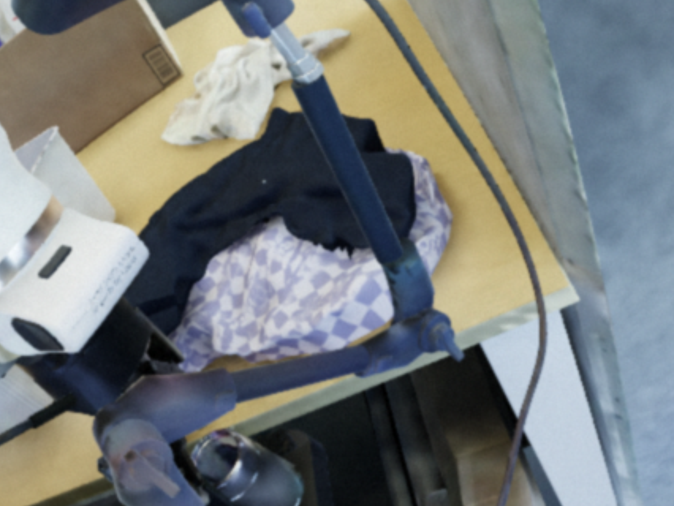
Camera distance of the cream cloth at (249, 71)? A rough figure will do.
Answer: approximately 96 cm
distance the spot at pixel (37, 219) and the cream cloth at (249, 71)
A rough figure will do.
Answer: approximately 71 cm
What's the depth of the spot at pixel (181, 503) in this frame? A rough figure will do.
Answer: approximately 26 cm
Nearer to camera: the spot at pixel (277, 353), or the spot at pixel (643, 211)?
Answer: the spot at pixel (643, 211)
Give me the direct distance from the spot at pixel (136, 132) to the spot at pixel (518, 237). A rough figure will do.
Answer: approximately 96 cm
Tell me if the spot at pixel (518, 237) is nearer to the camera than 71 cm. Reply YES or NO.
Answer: YES
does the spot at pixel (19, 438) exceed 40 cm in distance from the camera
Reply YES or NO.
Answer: YES
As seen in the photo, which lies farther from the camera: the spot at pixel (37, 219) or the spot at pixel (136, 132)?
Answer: the spot at pixel (136, 132)
